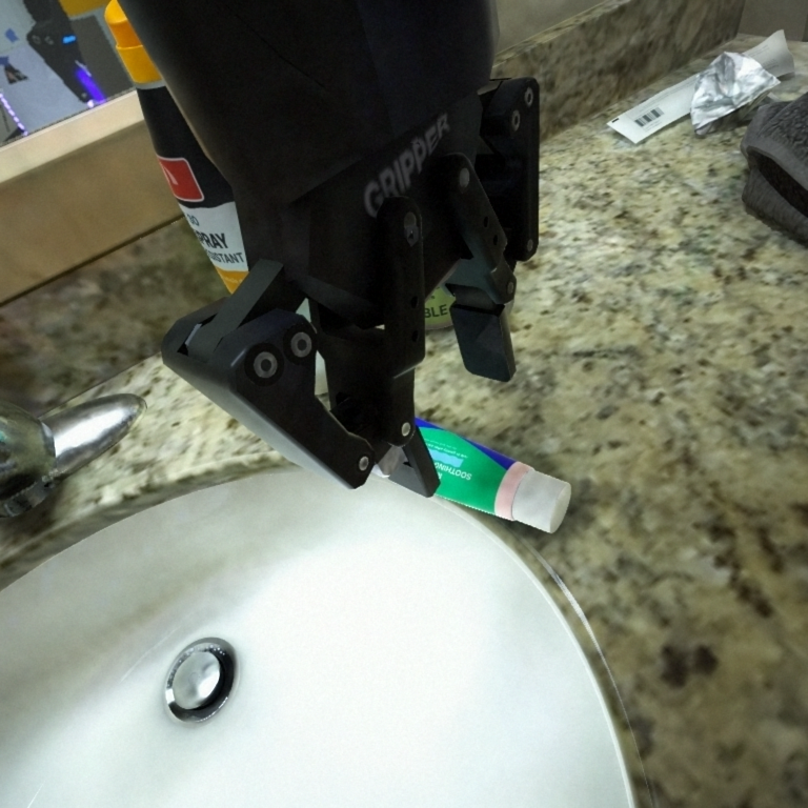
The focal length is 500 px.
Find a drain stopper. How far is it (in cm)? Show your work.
Position in the image: (189, 688)
Edges: (180, 664), (214, 698)
Span in pixels = sqrt((214 - 180)**2 + (698 - 664)**2) = 48 px
Physical span ~ 3.5 cm
Depth = focal length * physical span / span in pixels = 500 * 3.5 / 48 = 36.5 cm
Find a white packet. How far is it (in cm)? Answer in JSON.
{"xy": [672, 105], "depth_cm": 41.8}
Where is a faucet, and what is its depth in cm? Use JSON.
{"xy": [59, 439], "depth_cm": 30.5}
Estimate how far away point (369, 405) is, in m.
0.151
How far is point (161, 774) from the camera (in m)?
0.330
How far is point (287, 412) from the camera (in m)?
0.109
